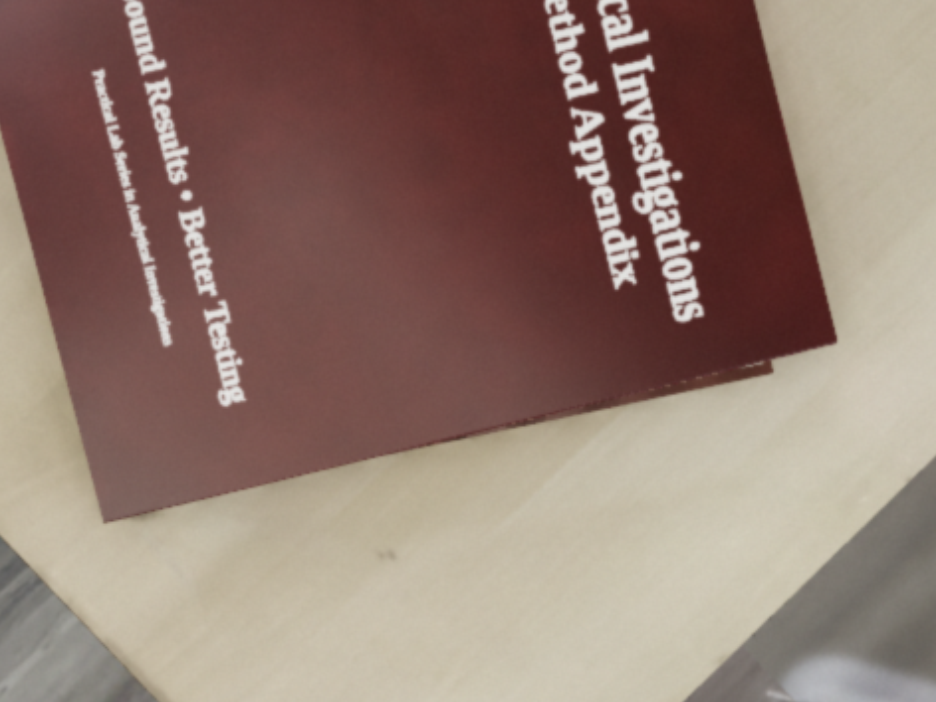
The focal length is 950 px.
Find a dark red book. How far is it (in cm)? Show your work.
Location: (272, 159)
Endpoints: (24, 220), (767, 51)
Size in the image = sqrt((767 - 24)^2 + (220 - 51)^2) = 762 px
True size: about 24.1 cm
Depth = focal length * true size / size in the image = 950 * 24.1 / 762 = 30.0 cm
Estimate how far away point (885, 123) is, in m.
0.342
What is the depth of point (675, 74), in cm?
30.2
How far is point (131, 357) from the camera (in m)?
0.297
